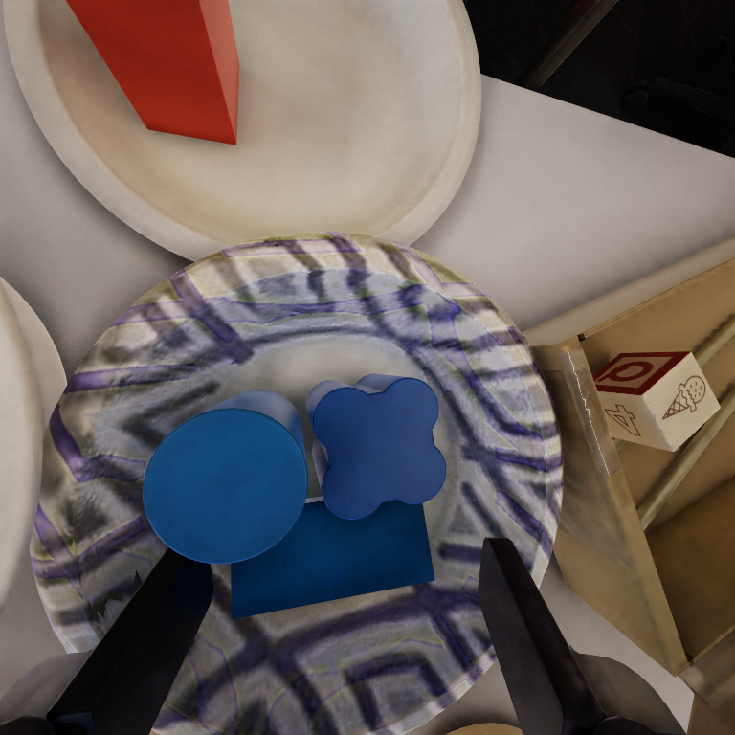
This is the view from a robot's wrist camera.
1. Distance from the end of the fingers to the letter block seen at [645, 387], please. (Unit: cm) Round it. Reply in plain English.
The letter block seen at [645, 387] lies roughly 12 centimeters from the fingertips.
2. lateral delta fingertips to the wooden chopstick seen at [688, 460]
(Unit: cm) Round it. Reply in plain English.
For the fingers to line up with the wooden chopstick seen at [688, 460], the hand should shift 16 centimeters to the right.
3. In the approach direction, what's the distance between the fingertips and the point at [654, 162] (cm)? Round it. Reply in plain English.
For the fingertips to be even with the point at [654, 162], the arm must advance 11 centimeters.
